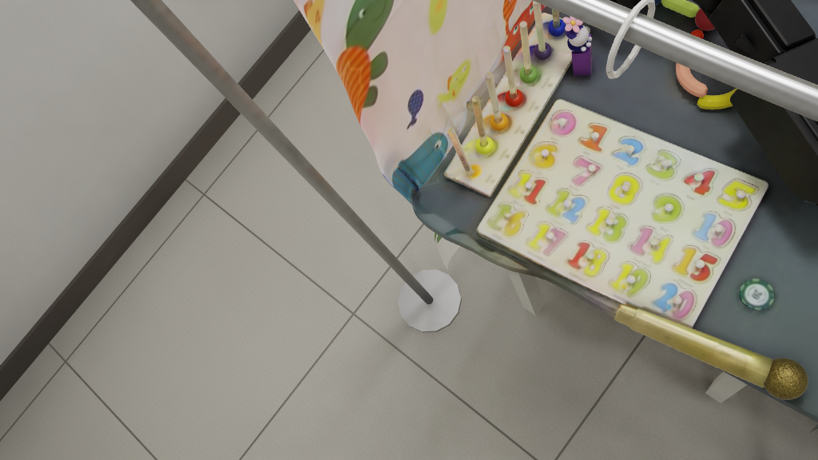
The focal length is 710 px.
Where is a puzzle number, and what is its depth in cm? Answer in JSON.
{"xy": [583, 261], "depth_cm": 93.9}
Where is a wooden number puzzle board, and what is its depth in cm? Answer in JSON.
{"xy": [724, 176], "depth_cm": 93.0}
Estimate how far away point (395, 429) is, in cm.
167.7
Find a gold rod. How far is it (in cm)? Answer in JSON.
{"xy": [740, 359], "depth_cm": 82.6}
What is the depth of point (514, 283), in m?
1.472
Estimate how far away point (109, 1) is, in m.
1.586
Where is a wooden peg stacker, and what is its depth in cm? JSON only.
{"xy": [496, 162], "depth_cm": 101.6}
